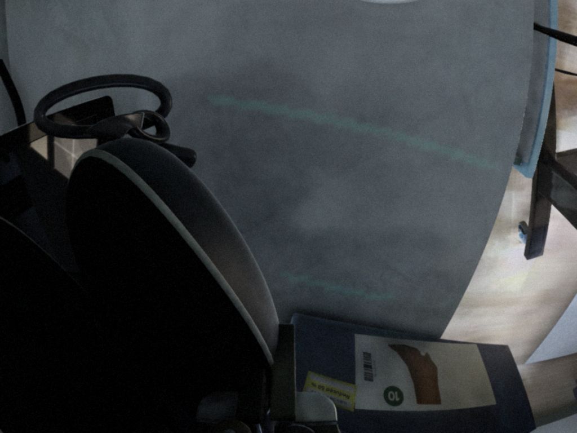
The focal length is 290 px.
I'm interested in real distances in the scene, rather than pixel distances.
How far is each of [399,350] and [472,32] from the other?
0.838 feet

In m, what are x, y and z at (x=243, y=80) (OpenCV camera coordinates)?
(-0.028, -0.083, 0.160)

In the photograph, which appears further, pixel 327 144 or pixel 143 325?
pixel 327 144

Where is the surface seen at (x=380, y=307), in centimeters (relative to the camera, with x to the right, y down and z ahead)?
(8.2, 8.1, 23.8)

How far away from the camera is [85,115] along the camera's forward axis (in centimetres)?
12.7

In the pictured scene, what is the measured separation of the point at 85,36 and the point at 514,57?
301 millimetres

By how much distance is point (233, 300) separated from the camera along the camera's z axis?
0.210 feet

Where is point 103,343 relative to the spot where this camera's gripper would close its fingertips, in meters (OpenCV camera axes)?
(-0.066, 0.003, -0.012)

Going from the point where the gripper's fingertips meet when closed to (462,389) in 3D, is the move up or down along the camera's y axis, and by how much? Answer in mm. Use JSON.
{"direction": "down", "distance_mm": 113}

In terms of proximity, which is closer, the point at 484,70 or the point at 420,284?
the point at 484,70

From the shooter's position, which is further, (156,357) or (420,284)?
(420,284)

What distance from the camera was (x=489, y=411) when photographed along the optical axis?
6.89 inches

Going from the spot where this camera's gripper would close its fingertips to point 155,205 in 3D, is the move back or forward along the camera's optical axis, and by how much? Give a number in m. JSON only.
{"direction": "back", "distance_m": 0.049}

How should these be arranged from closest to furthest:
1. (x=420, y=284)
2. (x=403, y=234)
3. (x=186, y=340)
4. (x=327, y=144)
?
(x=186, y=340) < (x=327, y=144) < (x=403, y=234) < (x=420, y=284)

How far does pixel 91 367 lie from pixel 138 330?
0.03m

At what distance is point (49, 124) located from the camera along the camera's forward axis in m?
0.06

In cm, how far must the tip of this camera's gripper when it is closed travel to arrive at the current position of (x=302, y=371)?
12.3

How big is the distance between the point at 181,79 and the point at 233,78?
37 millimetres

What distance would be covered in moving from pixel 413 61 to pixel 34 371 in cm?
22.9

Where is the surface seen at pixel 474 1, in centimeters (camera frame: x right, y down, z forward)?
(10.7, -12.3, 10.7)

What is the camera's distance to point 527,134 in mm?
344

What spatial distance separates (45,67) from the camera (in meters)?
0.17

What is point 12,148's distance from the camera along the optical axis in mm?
85

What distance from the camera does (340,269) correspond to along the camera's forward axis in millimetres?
222

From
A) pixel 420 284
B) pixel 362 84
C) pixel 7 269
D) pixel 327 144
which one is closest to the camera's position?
pixel 7 269

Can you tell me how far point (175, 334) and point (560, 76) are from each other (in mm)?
1066

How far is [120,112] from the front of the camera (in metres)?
0.18
